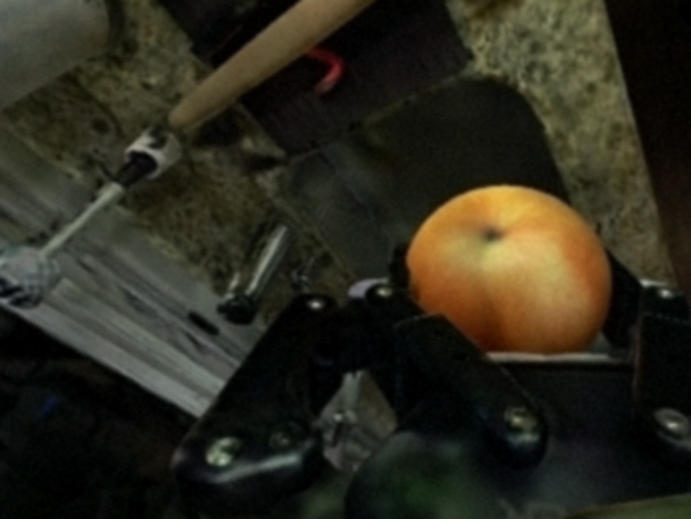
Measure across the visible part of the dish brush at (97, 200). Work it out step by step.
Physical span ≈ 28.6 cm
Edges: (0, 298), (168, 130)
Span in the image = √((168 - 0)² + (298 - 130)²) = 238 px
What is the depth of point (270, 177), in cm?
64.9
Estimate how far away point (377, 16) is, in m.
0.455
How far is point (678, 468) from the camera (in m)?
0.067
